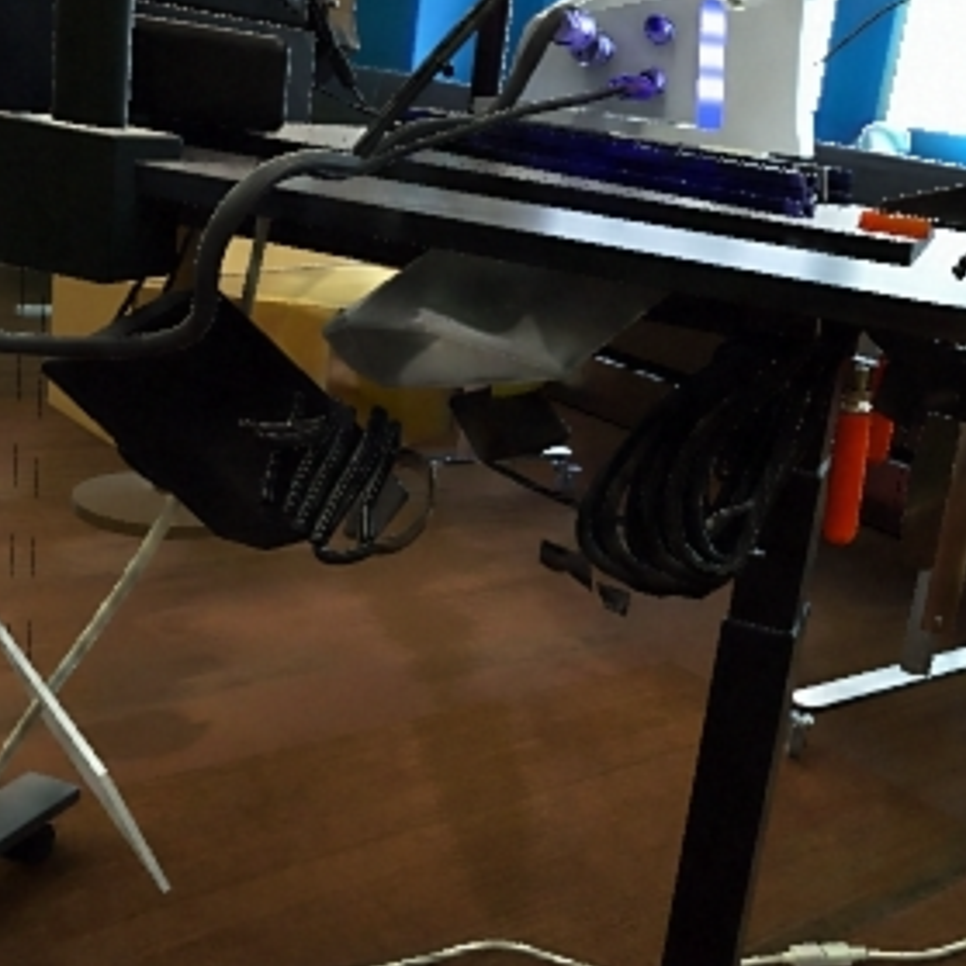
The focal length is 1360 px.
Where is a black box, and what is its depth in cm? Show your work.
Position in the image: (233, 74)
Edges: (200, 124), (214, 28)
Span in the image = sqrt((214 - 200)**2 + (124 - 28)**2) = 97 px
Actual span ~ 4.9 cm
Depth = focal length * actual span / span in the image = 1360 * 4.9 / 97 = 68.7 cm
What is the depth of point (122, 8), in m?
0.650
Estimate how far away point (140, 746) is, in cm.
174.6
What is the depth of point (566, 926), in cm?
151.0
